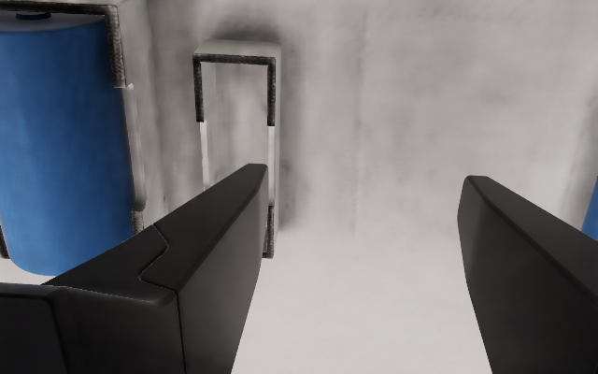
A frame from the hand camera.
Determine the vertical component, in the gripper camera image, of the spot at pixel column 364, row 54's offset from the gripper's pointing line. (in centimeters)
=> Up by 1.8cm.
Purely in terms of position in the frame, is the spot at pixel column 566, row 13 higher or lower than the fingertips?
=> Higher.
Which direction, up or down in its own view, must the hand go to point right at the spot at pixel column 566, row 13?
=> Up.
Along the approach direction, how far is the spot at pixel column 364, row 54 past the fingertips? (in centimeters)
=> Around 3.6cm.
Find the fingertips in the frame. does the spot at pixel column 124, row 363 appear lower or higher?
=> Lower.
